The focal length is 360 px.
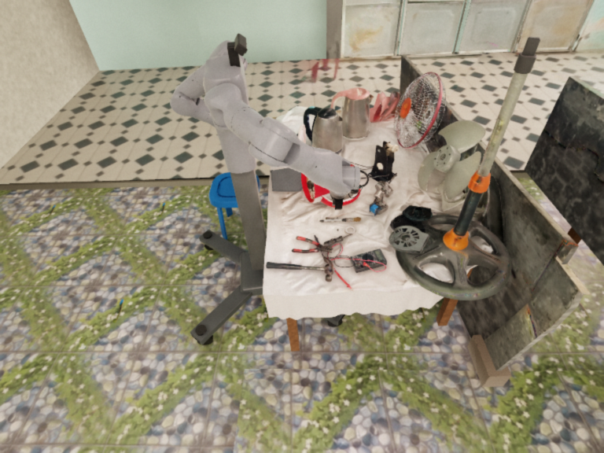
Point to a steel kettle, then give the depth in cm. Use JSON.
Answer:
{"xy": [359, 109], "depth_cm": 193.7}

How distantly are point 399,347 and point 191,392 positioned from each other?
3.472 ft

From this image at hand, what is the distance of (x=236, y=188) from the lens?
1584 millimetres

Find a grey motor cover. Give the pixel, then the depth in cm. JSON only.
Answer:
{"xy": [398, 237], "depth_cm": 147.3}

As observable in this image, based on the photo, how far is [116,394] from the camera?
1.766m

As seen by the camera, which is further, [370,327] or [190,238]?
[190,238]

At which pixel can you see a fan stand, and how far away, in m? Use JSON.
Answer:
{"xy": [451, 244], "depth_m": 1.360}

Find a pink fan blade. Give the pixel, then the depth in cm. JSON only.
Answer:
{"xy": [386, 108], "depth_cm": 218.6}

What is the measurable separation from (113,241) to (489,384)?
7.902 feet

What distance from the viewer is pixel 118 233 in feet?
8.364

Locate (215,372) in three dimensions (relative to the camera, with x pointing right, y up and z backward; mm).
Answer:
(-431, -731, -1819)

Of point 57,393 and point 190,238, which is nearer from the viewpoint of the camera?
point 57,393

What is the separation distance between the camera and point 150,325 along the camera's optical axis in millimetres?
2022

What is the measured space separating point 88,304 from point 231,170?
1.351m

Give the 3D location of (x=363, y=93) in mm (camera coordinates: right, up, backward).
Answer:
(330, 709, -1944)

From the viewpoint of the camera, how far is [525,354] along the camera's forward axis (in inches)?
71.90

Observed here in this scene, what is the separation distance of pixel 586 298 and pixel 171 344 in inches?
90.10

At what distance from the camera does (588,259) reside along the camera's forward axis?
2.197m

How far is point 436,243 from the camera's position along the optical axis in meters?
1.408

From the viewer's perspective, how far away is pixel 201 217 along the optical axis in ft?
8.624

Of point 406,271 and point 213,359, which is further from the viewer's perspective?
point 213,359

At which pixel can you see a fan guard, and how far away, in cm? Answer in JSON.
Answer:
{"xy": [404, 112], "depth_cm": 186.9}

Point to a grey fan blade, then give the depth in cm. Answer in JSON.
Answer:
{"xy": [458, 133], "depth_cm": 161.0}
